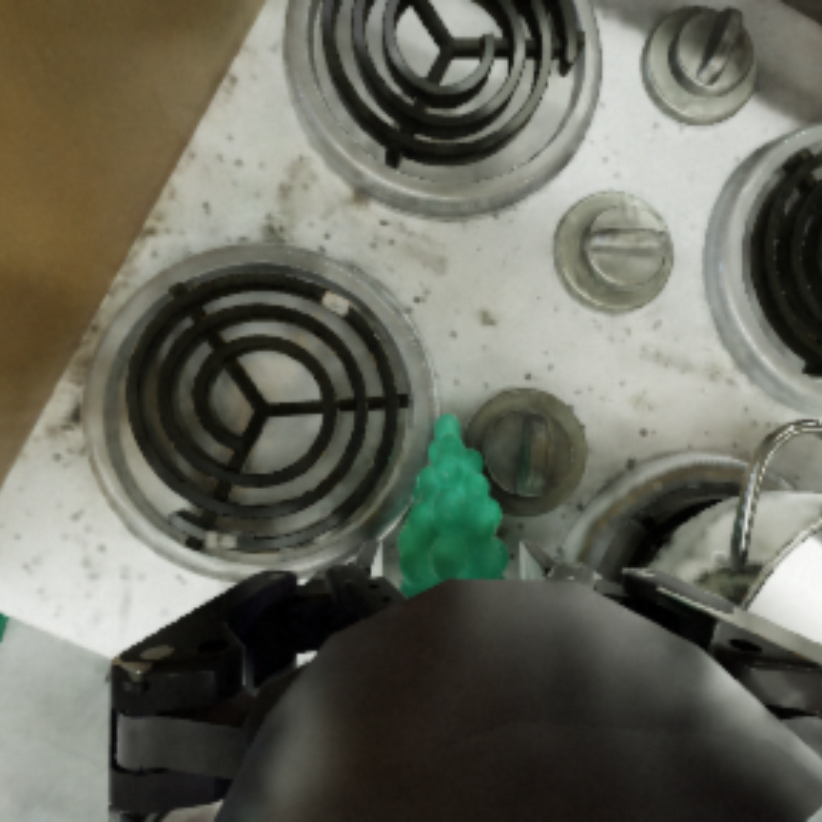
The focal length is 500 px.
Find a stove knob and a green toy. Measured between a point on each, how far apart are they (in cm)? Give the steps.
Stove knob: at (612, 246), depth ≈ 20.1 cm
Green toy: at (452, 546), depth ≈ 16.7 cm
Difference across the image ≈ 12.9 cm
Depth difference = 20.1 - 16.7 = 3.4 cm
Total distance = √(difference across the image² + depth difference²) = √(12.9² + 3.4²) = 13.3 cm
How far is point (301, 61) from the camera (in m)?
0.20
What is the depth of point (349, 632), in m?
0.06
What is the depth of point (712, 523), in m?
0.18
